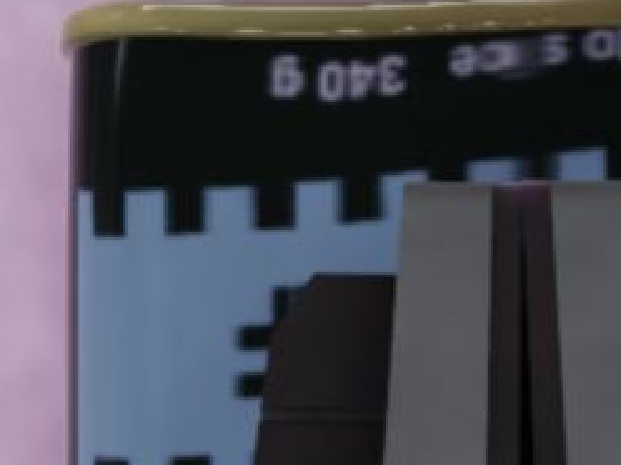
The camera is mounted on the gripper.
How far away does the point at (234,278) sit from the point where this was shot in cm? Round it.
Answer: 18 cm.
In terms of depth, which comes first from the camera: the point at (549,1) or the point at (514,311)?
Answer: The point at (514,311).
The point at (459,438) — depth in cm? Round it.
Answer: 9 cm.
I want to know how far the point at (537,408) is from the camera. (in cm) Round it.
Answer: 10 cm.
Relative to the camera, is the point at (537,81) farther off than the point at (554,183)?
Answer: Yes.
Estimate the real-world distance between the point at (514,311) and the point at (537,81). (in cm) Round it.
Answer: 8 cm.
